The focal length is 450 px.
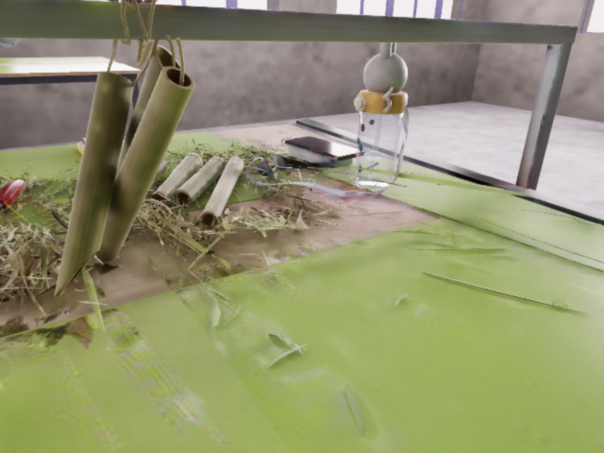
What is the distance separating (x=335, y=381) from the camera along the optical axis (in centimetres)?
36.3

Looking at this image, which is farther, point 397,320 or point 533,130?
point 533,130

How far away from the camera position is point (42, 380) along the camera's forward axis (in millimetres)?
355

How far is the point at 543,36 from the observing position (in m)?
0.667

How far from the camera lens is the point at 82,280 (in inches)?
19.68

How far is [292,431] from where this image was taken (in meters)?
0.317

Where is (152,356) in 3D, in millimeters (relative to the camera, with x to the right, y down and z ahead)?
(-129, 112, 385)

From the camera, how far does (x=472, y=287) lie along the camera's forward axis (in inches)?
19.82

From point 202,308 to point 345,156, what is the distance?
0.508 meters

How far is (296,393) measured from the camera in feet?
1.150

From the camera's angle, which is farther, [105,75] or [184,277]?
[184,277]

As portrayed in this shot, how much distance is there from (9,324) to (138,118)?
0.764 ft

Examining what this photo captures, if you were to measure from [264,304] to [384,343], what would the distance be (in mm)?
128

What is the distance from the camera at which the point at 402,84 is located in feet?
2.376

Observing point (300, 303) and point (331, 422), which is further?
point (300, 303)

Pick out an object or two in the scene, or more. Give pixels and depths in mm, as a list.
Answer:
- metal rail (426, 30): 542 mm
- clear water bottle (376, 142): 751 mm

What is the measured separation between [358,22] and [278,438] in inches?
16.41

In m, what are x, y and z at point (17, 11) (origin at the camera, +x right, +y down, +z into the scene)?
(-0.209, -0.158, 0.328)
